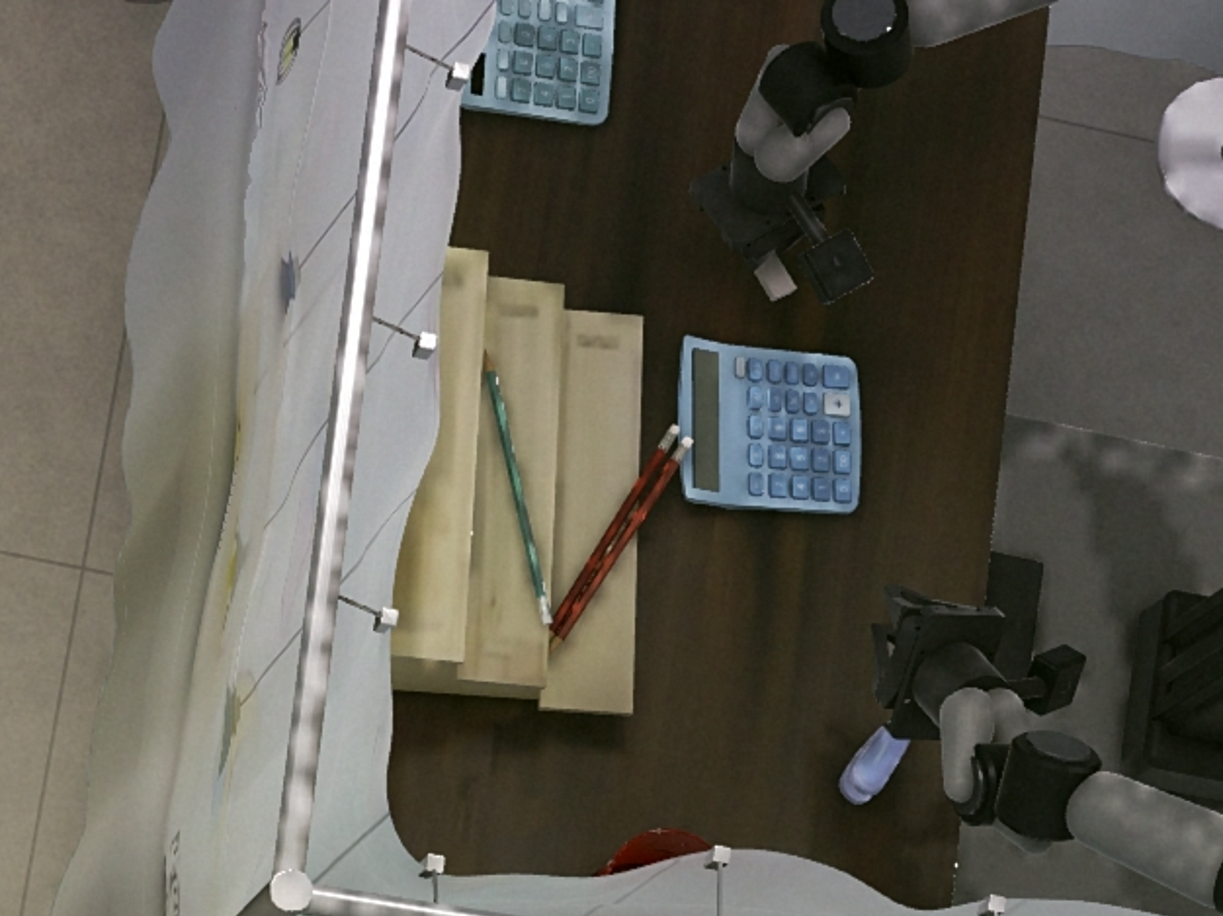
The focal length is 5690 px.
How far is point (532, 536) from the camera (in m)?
4.16
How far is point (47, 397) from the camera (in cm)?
498.7
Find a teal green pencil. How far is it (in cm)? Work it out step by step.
Pixel: (538, 588)
Opposite edges: (484, 347), (547, 624)
Apparent size = √((547 − 484)² + (624 − 347)²) = 284 px
Physical size ≈ 21.2 cm
Depth = focal length × physical size ÷ apparent size = 5690 × 21.2 ÷ 284 = 424.7 cm
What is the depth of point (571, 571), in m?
4.23
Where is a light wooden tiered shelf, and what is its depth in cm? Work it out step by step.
Pixel: (557, 405)
Opposite edges: (509, 696), (537, 281)
Apparent size = √((537 − 509)² + (696 − 281)²) = 416 px
Physical size ≈ 31.5 cm
Depth = focal length × physical size ÷ apparent size = 5690 × 31.5 ÷ 416 = 430.9 cm
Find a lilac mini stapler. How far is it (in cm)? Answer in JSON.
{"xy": [874, 774], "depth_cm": 428.0}
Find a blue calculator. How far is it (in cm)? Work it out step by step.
Pixel: (768, 409)
Opposite edges: (765, 509), (772, 350)
Apparent size = √((772 − 765)² + (509 − 350)²) = 159 px
Physical size ≈ 12.6 cm
Depth = focal length × physical size ÷ apparent size = 5690 × 12.6 ÷ 159 = 450.9 cm
